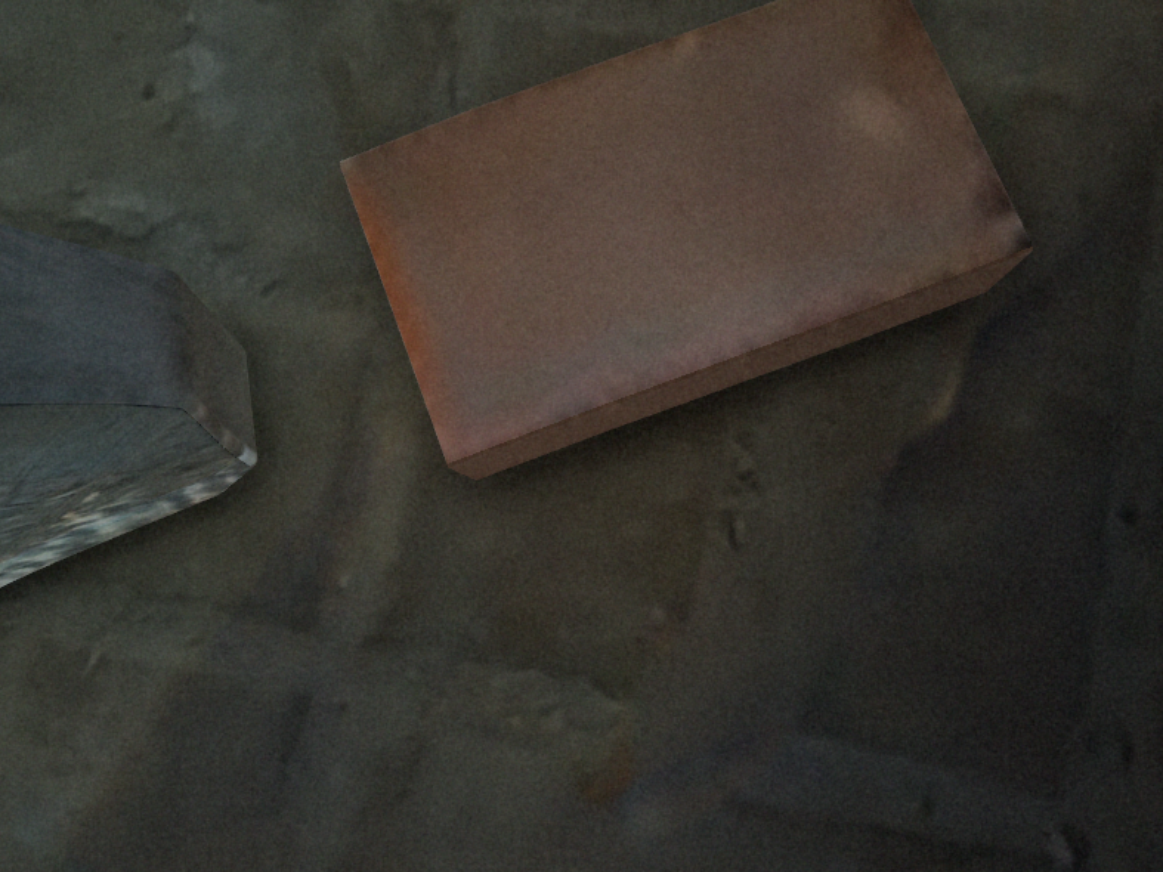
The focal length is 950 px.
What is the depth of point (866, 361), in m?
0.270
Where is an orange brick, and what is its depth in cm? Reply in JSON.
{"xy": [705, 148], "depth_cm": 23.0}
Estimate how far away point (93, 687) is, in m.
0.286
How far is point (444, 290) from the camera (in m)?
0.231
